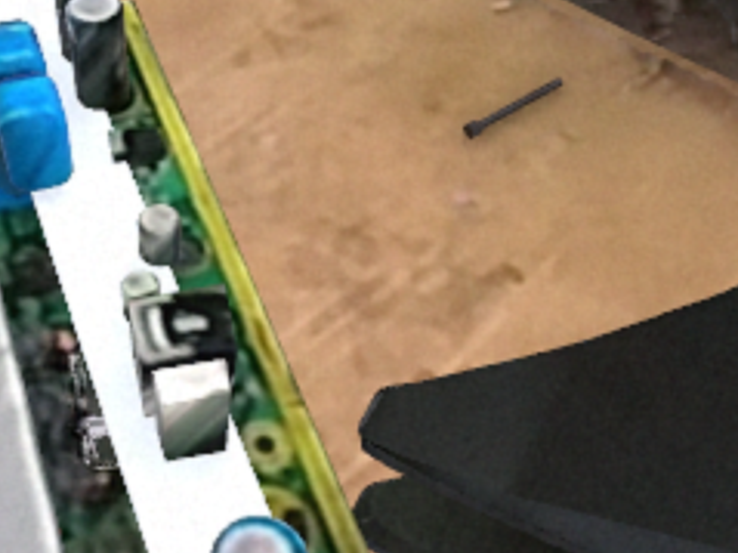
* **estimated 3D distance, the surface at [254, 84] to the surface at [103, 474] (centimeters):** 52.1
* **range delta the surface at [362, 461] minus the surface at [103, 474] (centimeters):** 32.5
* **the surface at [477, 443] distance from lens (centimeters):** 17.7
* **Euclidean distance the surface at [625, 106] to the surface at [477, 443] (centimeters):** 51.9
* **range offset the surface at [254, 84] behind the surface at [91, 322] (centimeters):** 46.9
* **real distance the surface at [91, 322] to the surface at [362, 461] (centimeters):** 32.1
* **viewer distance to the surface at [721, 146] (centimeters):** 63.5
